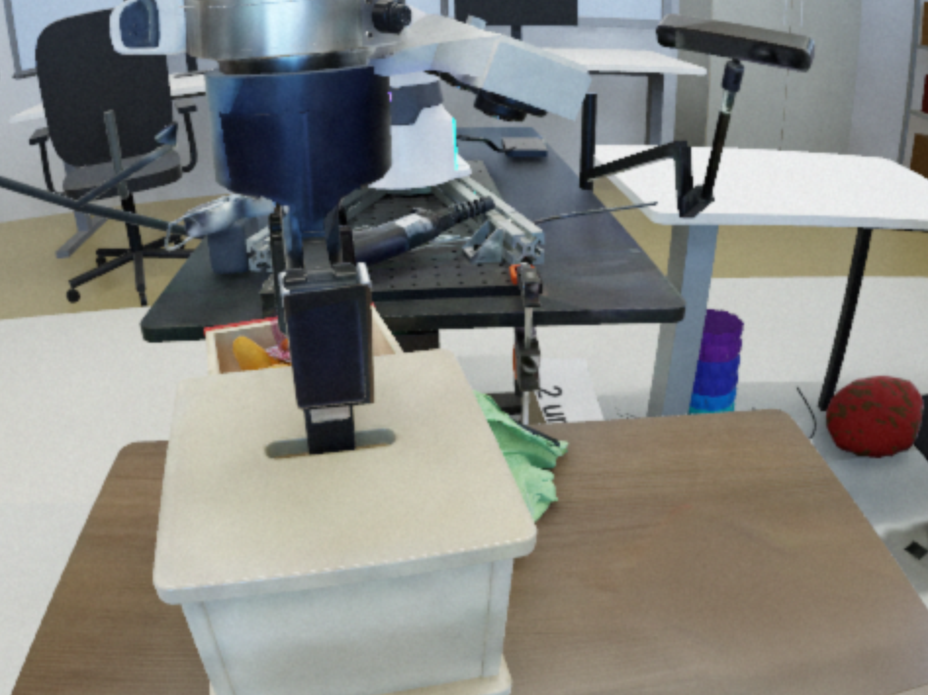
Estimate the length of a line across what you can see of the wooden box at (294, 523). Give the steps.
Real span ≈ 14.7 cm
Edge pixels: (156, 542), (520, 494)
Span in the image = sqrt((520 - 156)^2 + (542 - 494)^2) = 367 px
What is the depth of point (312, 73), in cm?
24.1
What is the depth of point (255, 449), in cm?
32.1
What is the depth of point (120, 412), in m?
2.008
